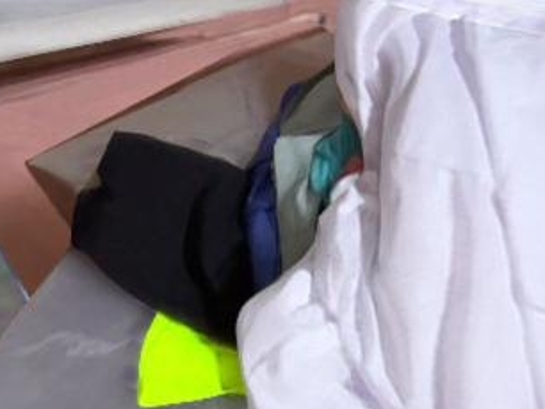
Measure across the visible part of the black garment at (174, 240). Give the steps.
Real span ≈ 16.1 cm
Opposite edges: (142, 302), (220, 156)
Apparent span = √((220 − 142)² + (302 − 156)²) = 166 px
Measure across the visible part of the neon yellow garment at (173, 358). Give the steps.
Real span ≈ 7.0 cm
Opposite edges: (141, 362), (229, 352)
Apparent span = √((229 − 141)² + (362 − 352)²) = 89 px
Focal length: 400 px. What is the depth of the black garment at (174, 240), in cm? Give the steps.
Depth = focal length × real span / apparent span = 400 × 16.1 / 166 = 38.8 cm
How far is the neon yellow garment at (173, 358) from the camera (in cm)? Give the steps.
Depth = focal length × real span / apparent span = 400 × 7.0 / 89 = 31.5 cm
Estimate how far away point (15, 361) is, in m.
0.319
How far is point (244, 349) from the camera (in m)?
0.233
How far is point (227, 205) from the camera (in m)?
0.395
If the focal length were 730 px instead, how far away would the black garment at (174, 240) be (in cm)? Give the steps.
Depth = focal length × real span / apparent span = 730 × 16.1 / 166 = 70.8 cm
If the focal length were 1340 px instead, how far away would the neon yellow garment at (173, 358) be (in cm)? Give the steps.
Depth = focal length × real span / apparent span = 1340 × 7.0 / 89 = 105.4 cm
